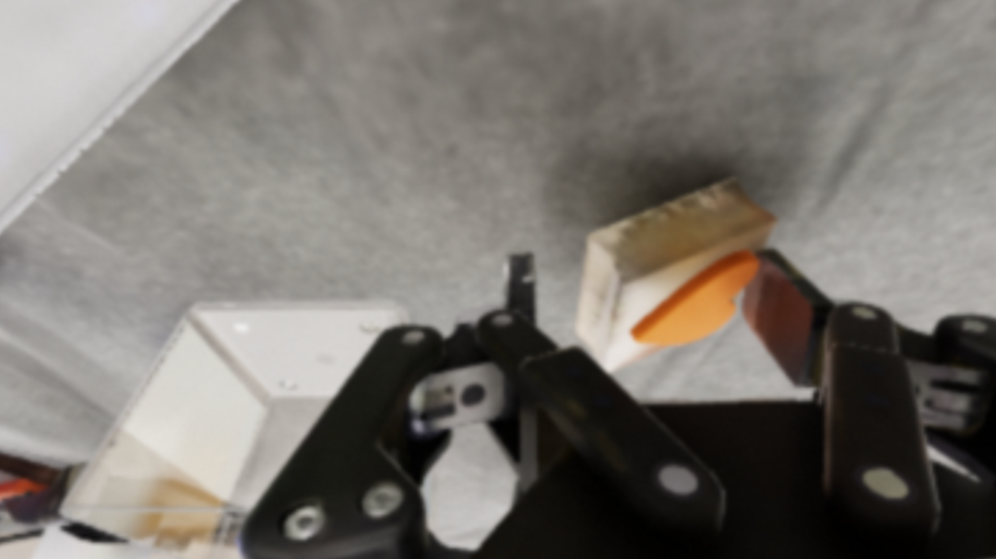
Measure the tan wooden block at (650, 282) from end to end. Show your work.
Actual size ≈ 5.7 cm
Edges: (578, 311), (768, 237)
Apparent size = √((768 − 578)² + (311 − 237)²) = 204 px
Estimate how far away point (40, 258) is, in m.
0.198
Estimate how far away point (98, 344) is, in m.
0.248
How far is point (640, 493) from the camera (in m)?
0.071
